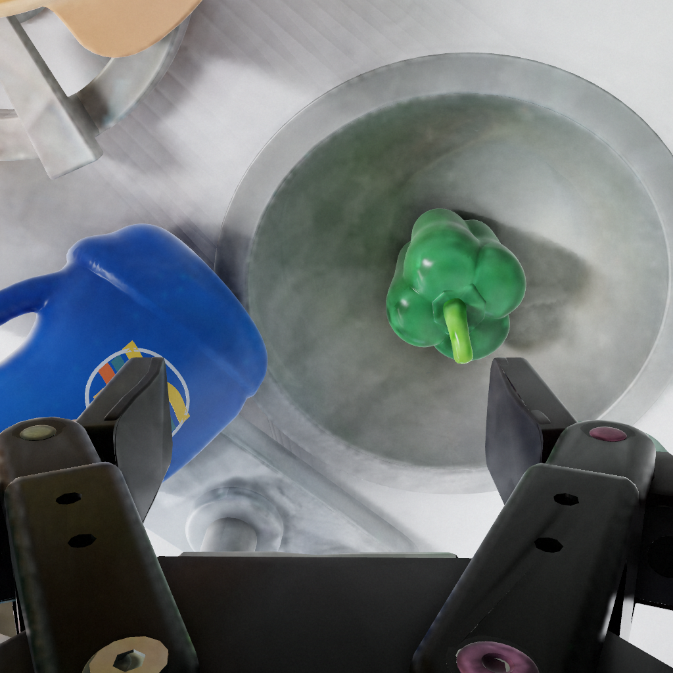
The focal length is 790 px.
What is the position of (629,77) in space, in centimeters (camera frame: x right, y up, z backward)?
(8.7, 7.7, -23.5)

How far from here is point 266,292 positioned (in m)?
0.29

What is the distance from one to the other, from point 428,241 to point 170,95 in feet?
0.32

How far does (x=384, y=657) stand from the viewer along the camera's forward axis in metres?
0.07

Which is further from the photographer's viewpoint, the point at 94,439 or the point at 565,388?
the point at 565,388

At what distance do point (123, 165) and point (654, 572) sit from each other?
0.21m

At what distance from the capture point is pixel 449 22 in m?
0.23

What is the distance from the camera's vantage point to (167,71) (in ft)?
0.80

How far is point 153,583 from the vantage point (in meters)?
0.06

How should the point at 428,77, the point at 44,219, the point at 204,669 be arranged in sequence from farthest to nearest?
the point at 44,219 > the point at 428,77 > the point at 204,669

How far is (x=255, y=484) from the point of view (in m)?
0.30

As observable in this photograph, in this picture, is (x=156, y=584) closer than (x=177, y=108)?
Yes

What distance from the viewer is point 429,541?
324mm

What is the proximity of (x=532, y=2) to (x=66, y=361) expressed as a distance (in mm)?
168

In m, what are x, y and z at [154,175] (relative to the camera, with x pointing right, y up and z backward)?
(-0.060, 0.053, -0.260)

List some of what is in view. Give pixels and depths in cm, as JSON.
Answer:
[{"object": "green pepper", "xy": [476, 296], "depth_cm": 27.1}]

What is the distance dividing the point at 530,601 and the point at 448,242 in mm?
213

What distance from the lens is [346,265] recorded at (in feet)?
1.05
